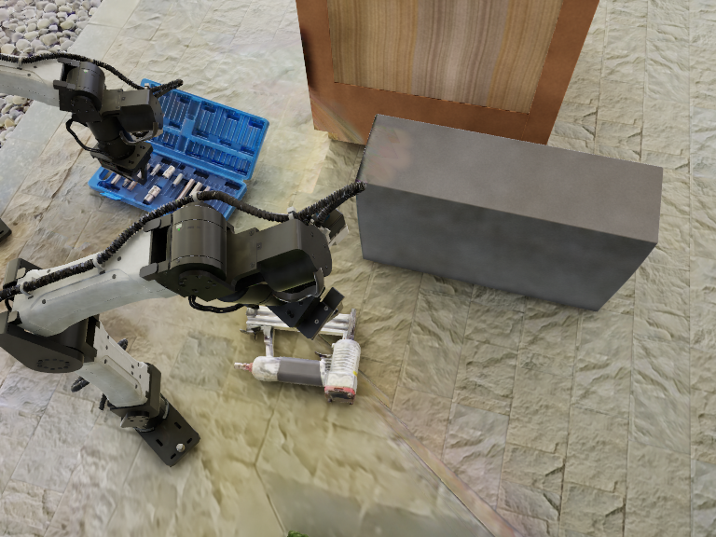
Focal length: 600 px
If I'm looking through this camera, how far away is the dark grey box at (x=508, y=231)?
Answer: I'd estimate 94.5 cm.
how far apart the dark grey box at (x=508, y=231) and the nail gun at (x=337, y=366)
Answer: Best guess: 36.9 cm.
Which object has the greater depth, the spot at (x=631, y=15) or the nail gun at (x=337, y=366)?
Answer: I think the spot at (x=631, y=15).
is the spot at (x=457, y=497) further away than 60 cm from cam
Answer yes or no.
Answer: Yes
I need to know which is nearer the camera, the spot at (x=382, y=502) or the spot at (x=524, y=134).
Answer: Going with the spot at (x=382, y=502).
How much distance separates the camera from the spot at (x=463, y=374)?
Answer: 107.4 cm or so.
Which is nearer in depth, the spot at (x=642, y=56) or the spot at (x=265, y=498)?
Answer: The spot at (x=265, y=498), I think.
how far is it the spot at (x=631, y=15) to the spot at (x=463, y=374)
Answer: Looks like 105.6 cm.
